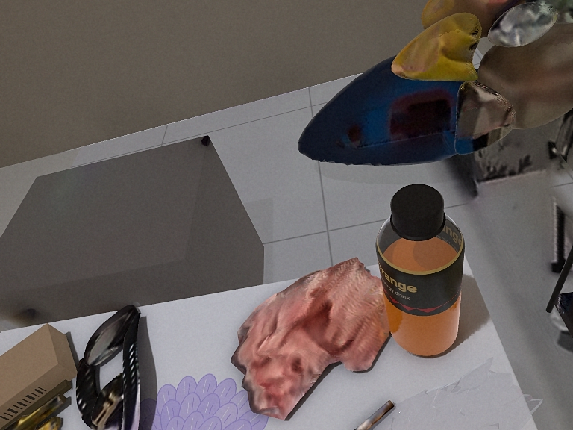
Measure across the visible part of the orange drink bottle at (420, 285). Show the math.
Physical size ≈ 5.3 cm
Edges: (382, 288), (461, 283)
Size in pixels = √((461 − 382)² + (288 − 283)²) = 79 px
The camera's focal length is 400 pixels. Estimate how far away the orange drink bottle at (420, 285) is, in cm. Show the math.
Distance from the camera = focal length × physical size / size in pixels = 400 × 5.3 / 79 = 26.8 cm
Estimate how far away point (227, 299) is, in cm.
43.5
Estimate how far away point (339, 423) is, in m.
0.325
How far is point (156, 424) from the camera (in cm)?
36.5
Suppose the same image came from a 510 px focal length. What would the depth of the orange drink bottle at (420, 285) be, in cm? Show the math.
Distance from the camera = focal length × physical size / size in pixels = 510 × 5.3 / 79 = 34.2 cm
